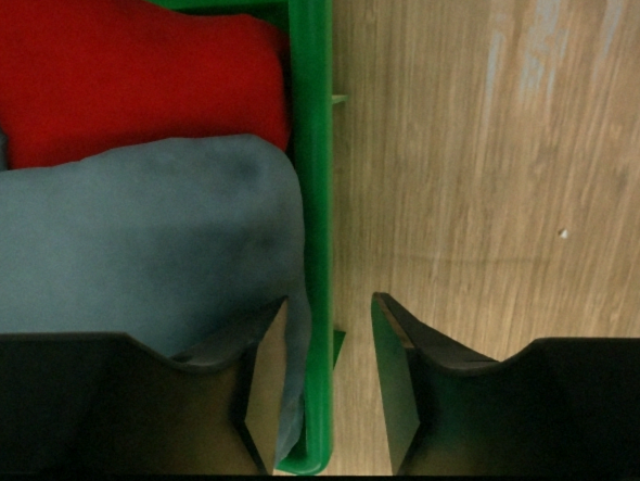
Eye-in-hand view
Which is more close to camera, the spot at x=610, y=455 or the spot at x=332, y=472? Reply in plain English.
The nearer one is the spot at x=610, y=455.

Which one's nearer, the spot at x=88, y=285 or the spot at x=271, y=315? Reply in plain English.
The spot at x=88, y=285 is nearer.

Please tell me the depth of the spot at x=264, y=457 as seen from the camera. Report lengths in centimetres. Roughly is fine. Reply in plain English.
It's 10 centimeters away.

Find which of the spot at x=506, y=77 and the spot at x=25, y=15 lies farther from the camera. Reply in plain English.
The spot at x=506, y=77, by depth.

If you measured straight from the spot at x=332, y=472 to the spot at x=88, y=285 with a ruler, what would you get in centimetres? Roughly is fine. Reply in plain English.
Roughly 27 centimeters.

